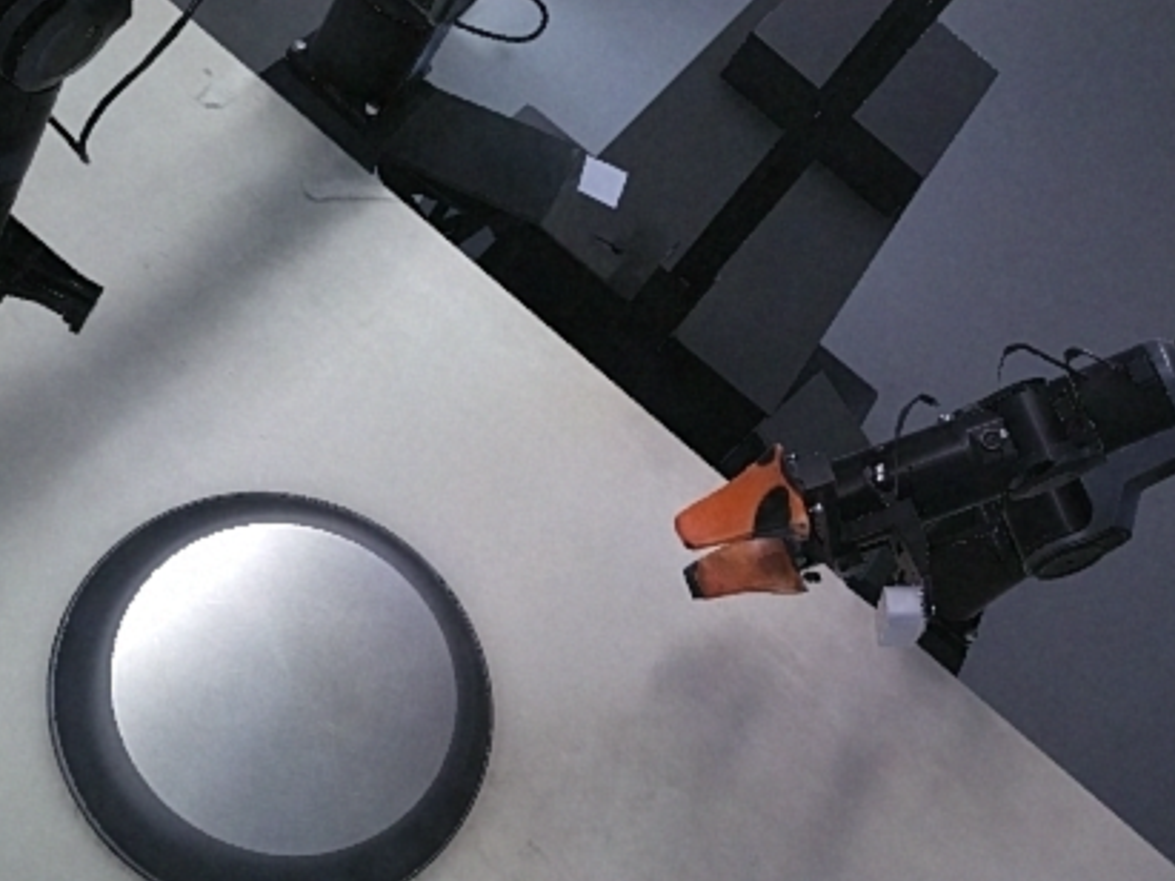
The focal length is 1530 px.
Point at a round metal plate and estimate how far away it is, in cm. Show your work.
Pixel: (212, 673)
Edge pixels: (46, 702), (491, 702)
Size in pixels = 491 − 46 = 445 px
Actual size ≈ 25.3 cm
Depth = focal length × actual size ÷ size in pixels = 1530 × 25.3 ÷ 445 = 87.0 cm
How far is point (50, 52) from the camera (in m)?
0.650
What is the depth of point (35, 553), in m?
0.865
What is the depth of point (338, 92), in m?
1.128
